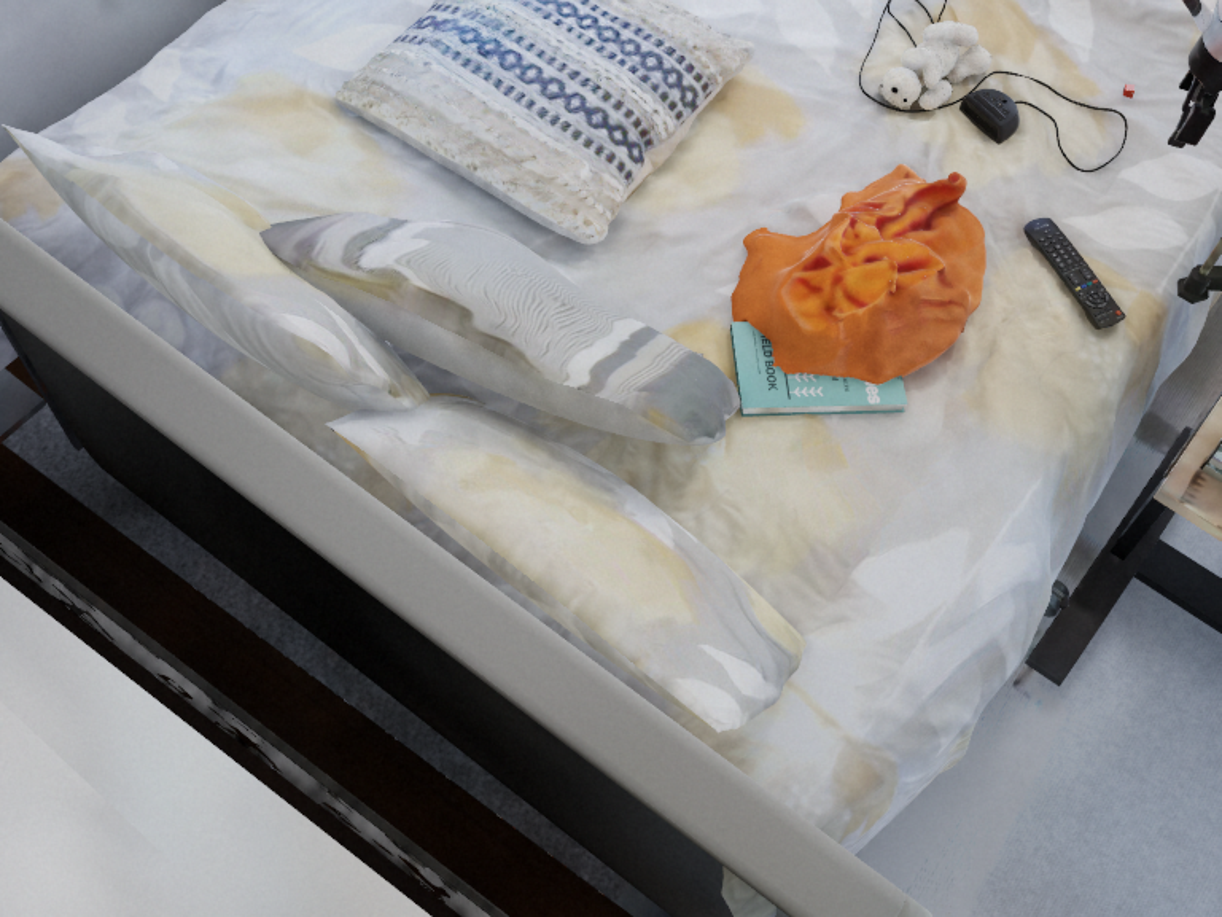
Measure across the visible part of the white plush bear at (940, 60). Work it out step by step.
True size ≈ 18.8 cm
Opposite edges: (889, 101), (978, 31)
Apparent size = √((978 − 889)² + (101 − 31)²) = 113 px
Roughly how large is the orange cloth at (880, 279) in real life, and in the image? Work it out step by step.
True size ≈ 38.0 cm
Opposite edges: (762, 333), (984, 232)
Apparent size = √((984 − 762)² + (333 − 232)²) = 244 px
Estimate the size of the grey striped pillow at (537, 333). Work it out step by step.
True size ≈ 62.2 cm
Opposite edges: (306, 218), (725, 427)
Apparent size = √((725 − 306)² + (427 − 218)²) = 468 px
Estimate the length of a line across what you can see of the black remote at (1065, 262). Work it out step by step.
True size ≈ 21.5 cm
Opposite edges: (1033, 219), (1113, 326)
Apparent size = √((1113 − 1033)² + (326 − 219)²) = 134 px
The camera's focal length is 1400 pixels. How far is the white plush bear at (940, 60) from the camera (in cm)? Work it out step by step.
Distance = focal length × true size ÷ apparent size = 1400 × 18.8 ÷ 113 = 232.9 cm
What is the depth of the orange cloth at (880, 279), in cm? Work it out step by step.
Distance = focal length × true size ÷ apparent size = 1400 × 38.0 ÷ 244 = 218.0 cm
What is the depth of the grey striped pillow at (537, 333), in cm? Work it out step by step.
Distance = focal length × true size ÷ apparent size = 1400 × 62.2 ÷ 468 = 186.1 cm
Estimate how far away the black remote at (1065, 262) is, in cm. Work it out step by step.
Distance = focal length × true size ÷ apparent size = 1400 × 21.5 ÷ 134 = 224.6 cm
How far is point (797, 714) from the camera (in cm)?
183.8
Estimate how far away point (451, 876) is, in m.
2.166
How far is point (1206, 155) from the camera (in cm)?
230.1
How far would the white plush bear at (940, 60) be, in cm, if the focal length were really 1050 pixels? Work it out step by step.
Distance = focal length × true size ÷ apparent size = 1050 × 18.8 ÷ 113 = 174.7 cm
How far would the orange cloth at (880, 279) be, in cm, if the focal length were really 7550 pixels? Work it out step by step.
Distance = focal length × true size ÷ apparent size = 7550 × 38.0 ÷ 244 = 1175.8 cm
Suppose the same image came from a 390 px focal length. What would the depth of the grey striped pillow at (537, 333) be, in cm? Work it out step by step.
Distance = focal length × true size ÷ apparent size = 390 × 62.2 ÷ 468 = 51.8 cm
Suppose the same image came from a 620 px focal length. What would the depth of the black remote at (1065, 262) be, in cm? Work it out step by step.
Distance = focal length × true size ÷ apparent size = 620 × 21.5 ÷ 134 = 99.5 cm
